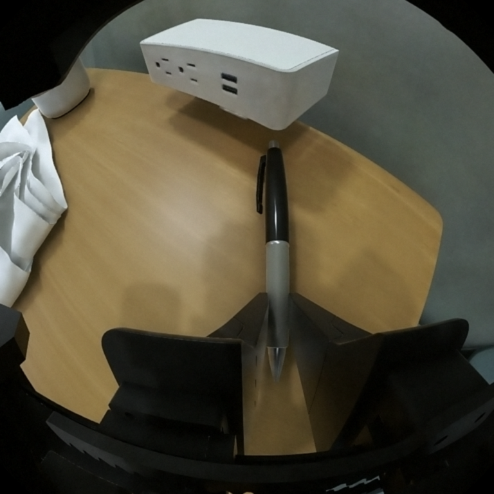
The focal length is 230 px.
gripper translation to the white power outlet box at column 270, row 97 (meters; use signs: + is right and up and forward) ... [+0.00, +0.11, +0.02]
